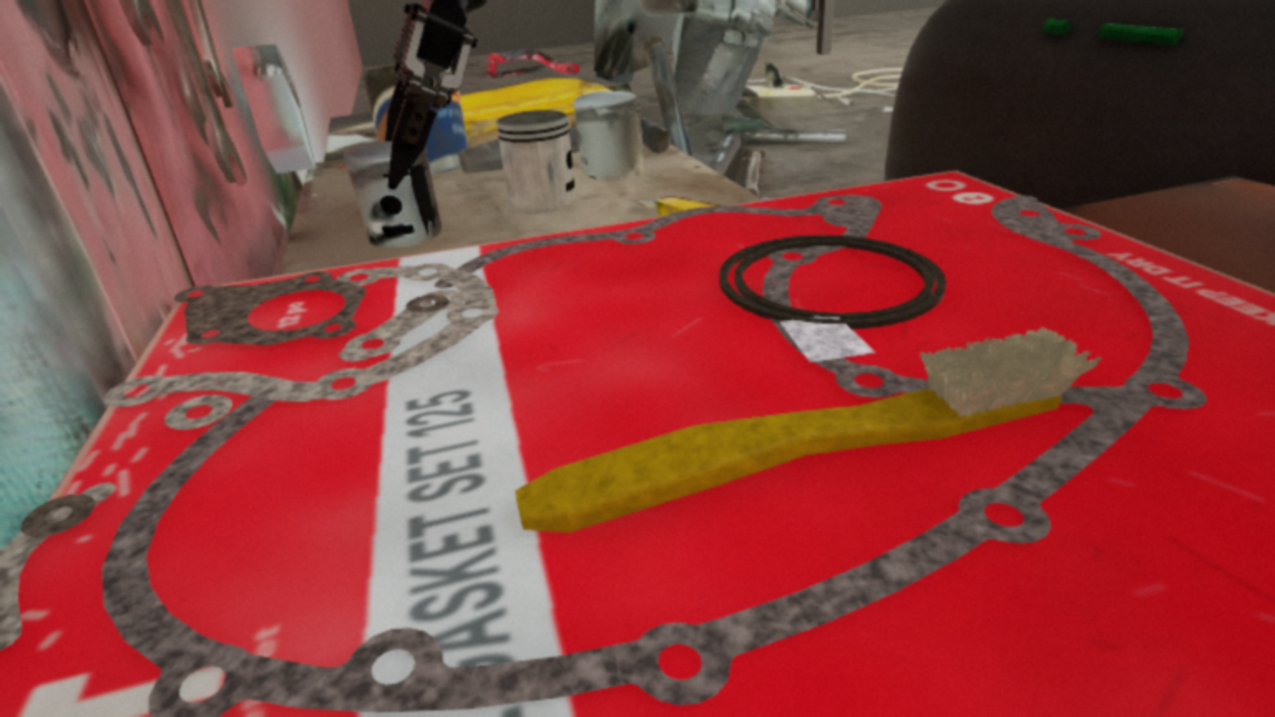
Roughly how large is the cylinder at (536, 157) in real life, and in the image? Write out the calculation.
Real size ≈ 7.7 cm
Edges: (530, 111), (545, 212)
Apparent size = sqrt((545 - 530)^2 + (212 - 111)^2) = 102 px
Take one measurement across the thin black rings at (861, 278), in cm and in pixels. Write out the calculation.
Real size ≈ 5.8 cm
Edges: (733, 278), (934, 278)
Apparent size = 934 - 733 = 201 px
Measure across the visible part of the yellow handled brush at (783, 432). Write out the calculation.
Real size ≈ 11.9 cm
Edges: (516, 500), (1087, 356)
Apparent size = sqrt((1087 - 516)^2 + (500 - 356)^2) = 589 px
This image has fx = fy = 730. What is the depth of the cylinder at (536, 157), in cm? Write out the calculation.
Depth = focal length * real size / apparent size = 730 * 7.7 / 102 = 55.1 cm
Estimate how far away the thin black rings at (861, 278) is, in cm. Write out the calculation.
Depth = focal length * real size / apparent size = 730 * 5.8 / 201 = 21.1 cm
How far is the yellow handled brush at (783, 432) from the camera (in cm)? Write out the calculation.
Depth = focal length * real size / apparent size = 730 * 11.9 / 589 = 14.7 cm
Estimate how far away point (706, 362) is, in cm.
18.3
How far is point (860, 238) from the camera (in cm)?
24.4
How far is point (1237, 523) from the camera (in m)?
0.125
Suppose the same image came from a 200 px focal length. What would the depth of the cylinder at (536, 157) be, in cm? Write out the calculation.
Depth = focal length * real size / apparent size = 200 * 7.7 / 102 = 15.1 cm
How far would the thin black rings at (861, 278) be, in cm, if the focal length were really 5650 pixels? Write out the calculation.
Depth = focal length * real size / apparent size = 5650 * 5.8 / 201 = 163.0 cm
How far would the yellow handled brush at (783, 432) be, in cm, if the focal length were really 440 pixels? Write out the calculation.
Depth = focal length * real size / apparent size = 440 * 11.9 / 589 = 8.9 cm
